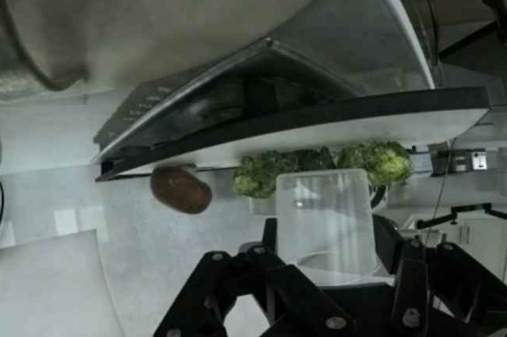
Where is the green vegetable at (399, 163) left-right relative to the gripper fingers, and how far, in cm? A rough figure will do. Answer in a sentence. To line the gripper up with the green vegetable at (399, 163), it needs to move 6 centimeters right.
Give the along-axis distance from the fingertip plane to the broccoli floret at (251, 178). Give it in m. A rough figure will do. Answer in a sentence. The broccoli floret at (251, 178) lies ahead of the gripper tips, along the gripper axis, by 0.04 meters.
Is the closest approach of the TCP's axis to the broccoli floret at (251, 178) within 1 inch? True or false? False.
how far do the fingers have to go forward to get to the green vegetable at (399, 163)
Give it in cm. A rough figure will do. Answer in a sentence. The axial distance from the jaws to the green vegetable at (399, 163) is 2 centimeters.
